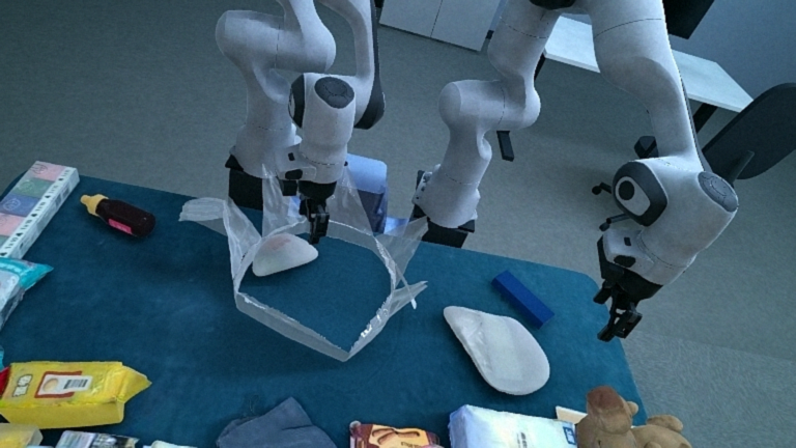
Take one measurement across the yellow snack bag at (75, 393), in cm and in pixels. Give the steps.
Physical size ~ 10.3 cm
Opposite edges: (75, 362), (75, 427)
Size in pixels = 427 - 362 = 65 px
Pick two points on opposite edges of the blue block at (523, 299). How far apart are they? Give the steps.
Physical size ~ 15.7 cm
Opposite edges: (497, 275), (547, 322)
Size in pixels = sqrt((547 - 497)**2 + (322 - 275)**2) = 69 px
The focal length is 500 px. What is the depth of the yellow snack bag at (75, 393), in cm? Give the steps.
Depth = focal length * physical size / size in pixels = 500 * 10.3 / 65 = 79.2 cm
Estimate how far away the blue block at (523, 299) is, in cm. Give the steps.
Depth = focal length * physical size / size in pixels = 500 * 15.7 / 69 = 113.8 cm
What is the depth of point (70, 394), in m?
0.714
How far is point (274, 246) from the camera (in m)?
1.064
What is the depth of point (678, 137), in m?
0.854
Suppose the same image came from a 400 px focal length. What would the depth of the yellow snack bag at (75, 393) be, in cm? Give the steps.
Depth = focal length * physical size / size in pixels = 400 * 10.3 / 65 = 63.4 cm
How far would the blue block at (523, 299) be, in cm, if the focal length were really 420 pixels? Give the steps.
Depth = focal length * physical size / size in pixels = 420 * 15.7 / 69 = 95.6 cm
